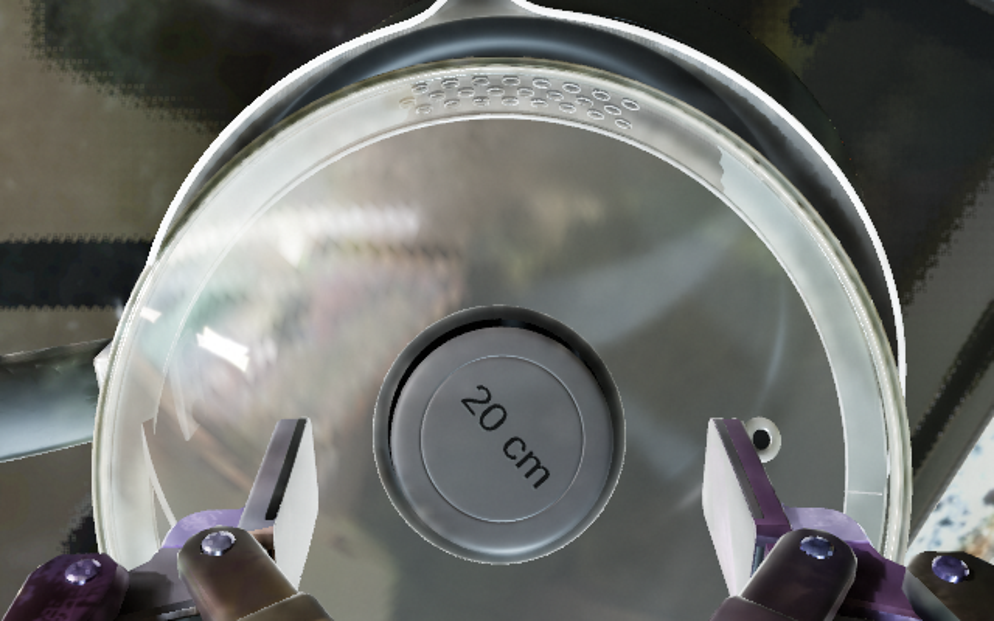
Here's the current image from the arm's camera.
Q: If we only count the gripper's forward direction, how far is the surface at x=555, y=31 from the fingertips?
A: 15.0 centimetres
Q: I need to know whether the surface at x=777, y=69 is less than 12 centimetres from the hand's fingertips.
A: Nope
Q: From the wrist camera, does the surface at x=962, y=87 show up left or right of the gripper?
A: Right
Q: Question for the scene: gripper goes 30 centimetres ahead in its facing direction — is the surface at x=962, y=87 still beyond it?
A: Nope
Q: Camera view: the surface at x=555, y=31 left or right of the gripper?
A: Right
